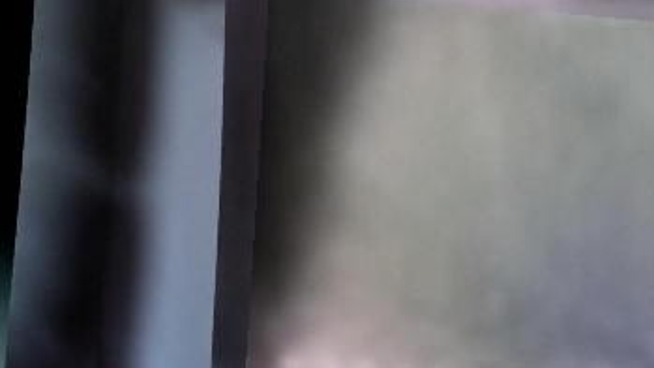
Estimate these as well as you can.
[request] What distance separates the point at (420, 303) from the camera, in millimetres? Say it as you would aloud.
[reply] One hundred eighty millimetres
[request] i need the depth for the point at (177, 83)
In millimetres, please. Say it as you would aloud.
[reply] Two hundred twenty-nine millimetres
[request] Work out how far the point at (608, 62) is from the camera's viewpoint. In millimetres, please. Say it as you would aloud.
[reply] One hundred eighty-six millimetres
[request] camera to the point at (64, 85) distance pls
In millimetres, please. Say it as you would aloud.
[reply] Two hundred three millimetres
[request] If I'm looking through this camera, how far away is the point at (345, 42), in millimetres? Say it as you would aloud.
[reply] One hundred eighty-four millimetres
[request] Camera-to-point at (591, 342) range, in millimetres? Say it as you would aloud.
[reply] One hundred eighty-one millimetres
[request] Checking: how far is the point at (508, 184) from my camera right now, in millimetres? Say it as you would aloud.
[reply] One hundred eighty-three millimetres
